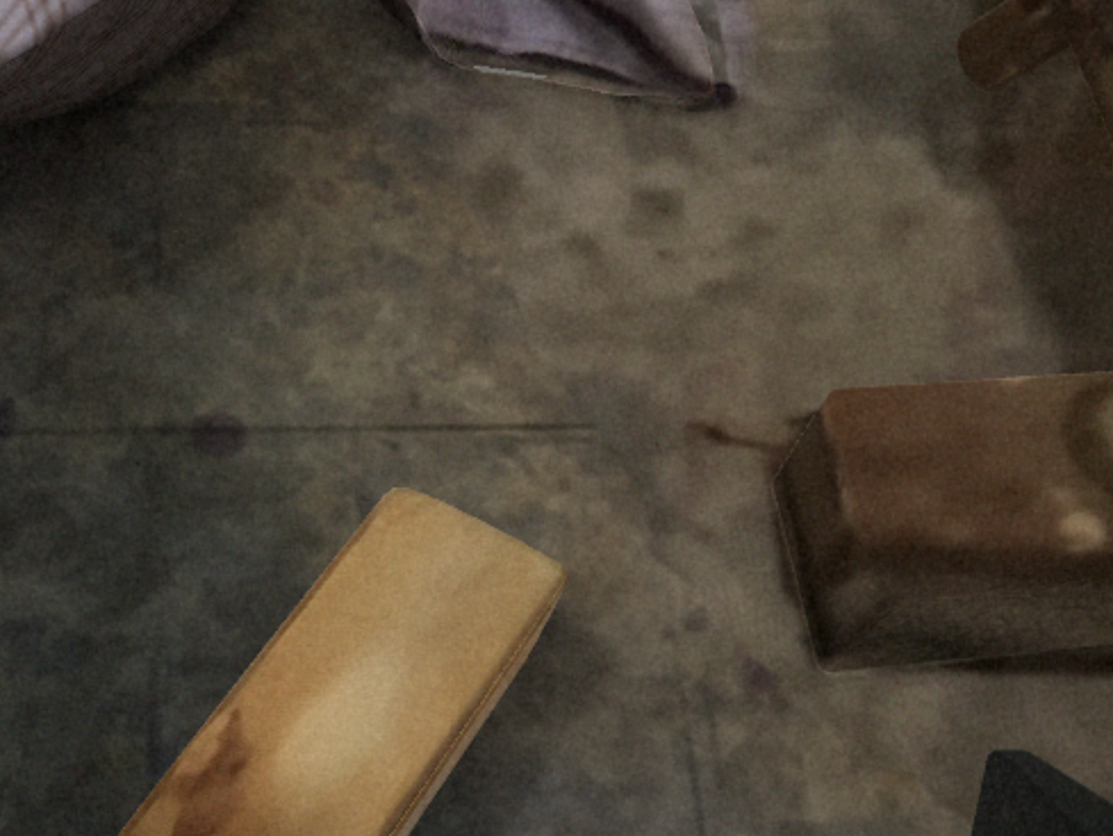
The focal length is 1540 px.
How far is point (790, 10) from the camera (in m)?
0.59
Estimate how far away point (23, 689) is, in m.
0.43
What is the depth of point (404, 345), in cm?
49.8
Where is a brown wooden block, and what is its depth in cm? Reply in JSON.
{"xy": [927, 543], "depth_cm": 42.4}
